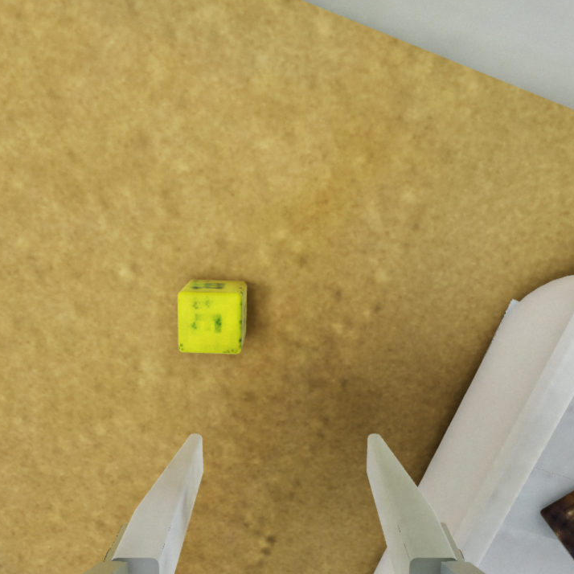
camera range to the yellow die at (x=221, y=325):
26.9 cm
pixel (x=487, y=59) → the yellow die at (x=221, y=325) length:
20.5 cm
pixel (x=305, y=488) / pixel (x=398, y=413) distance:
8.5 cm
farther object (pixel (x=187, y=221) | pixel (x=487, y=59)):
pixel (x=187, y=221)
